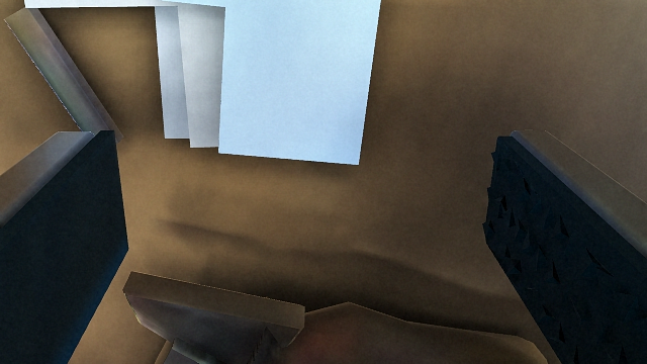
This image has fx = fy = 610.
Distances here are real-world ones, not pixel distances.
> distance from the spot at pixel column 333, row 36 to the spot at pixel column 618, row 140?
about 9.8 centimetres
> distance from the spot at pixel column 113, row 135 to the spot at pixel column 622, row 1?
about 14.8 centimetres
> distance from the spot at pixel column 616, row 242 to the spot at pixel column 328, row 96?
about 10.7 centimetres
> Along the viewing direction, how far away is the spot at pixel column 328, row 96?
about 16.0 centimetres
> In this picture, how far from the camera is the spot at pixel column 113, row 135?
about 9.1 centimetres
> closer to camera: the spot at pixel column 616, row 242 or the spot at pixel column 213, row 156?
the spot at pixel column 616, row 242
